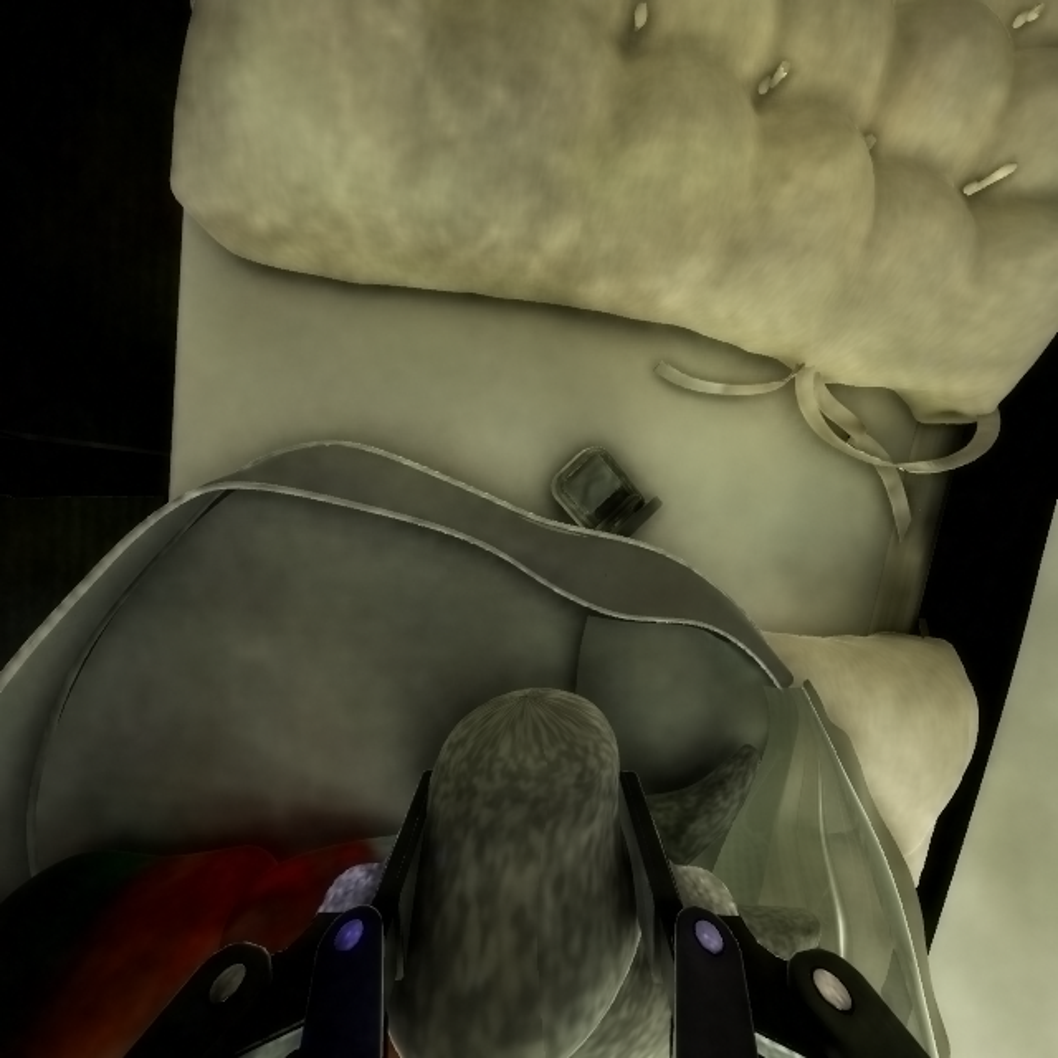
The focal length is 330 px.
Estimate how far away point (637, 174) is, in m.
0.12
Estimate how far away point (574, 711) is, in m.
0.10
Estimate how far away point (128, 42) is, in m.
0.69
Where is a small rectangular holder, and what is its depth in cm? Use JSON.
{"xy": [605, 486], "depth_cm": 18.9}
